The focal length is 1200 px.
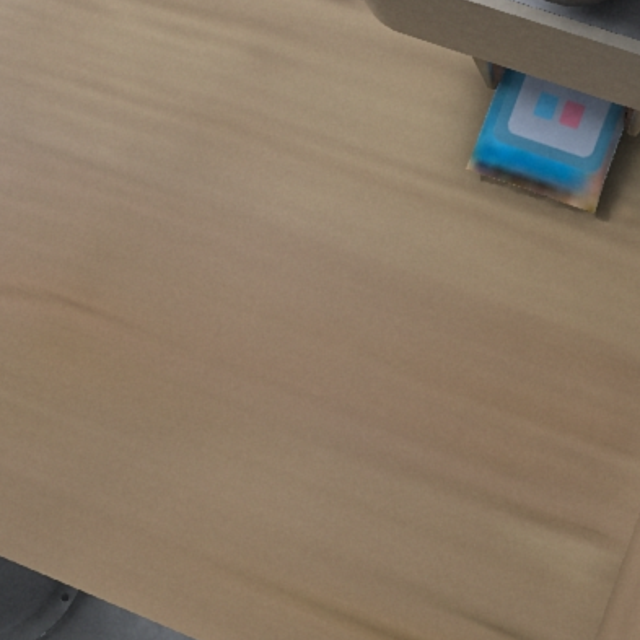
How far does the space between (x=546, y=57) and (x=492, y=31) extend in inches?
0.83

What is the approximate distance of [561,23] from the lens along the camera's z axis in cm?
32.2

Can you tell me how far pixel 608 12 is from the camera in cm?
32.0

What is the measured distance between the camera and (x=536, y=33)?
1.106 feet

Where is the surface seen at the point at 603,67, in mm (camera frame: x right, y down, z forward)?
(84, -75, 350)

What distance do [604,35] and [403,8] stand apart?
0.075 metres

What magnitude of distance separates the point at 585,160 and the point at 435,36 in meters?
0.112

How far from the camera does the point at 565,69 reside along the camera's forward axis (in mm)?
372

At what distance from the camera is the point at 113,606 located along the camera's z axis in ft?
3.099

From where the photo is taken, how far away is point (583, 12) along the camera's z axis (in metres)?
0.321

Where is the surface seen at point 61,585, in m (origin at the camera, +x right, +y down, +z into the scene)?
(-0.201, 0.205, 0.941)

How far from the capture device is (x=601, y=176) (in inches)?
18.89

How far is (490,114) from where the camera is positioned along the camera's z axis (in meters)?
0.489

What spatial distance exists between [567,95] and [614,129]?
2.4 centimetres

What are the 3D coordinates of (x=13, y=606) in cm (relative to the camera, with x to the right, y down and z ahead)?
(-21.9, 20.4, 86.8)

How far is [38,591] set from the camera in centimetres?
90.5
